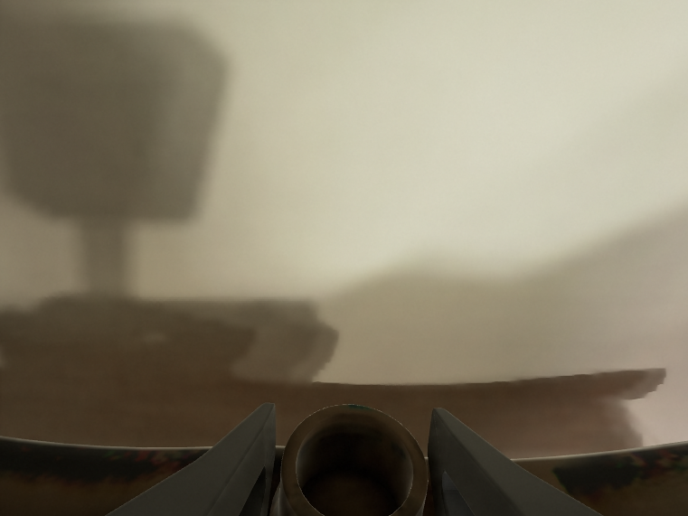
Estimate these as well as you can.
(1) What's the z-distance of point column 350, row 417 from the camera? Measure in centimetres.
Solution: 11.5
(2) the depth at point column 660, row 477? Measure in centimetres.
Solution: 12.5
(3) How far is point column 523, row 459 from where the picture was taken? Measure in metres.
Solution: 0.136
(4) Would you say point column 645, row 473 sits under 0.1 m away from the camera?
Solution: no
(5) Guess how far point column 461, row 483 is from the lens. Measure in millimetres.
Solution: 83
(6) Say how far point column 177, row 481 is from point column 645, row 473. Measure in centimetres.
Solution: 13.0
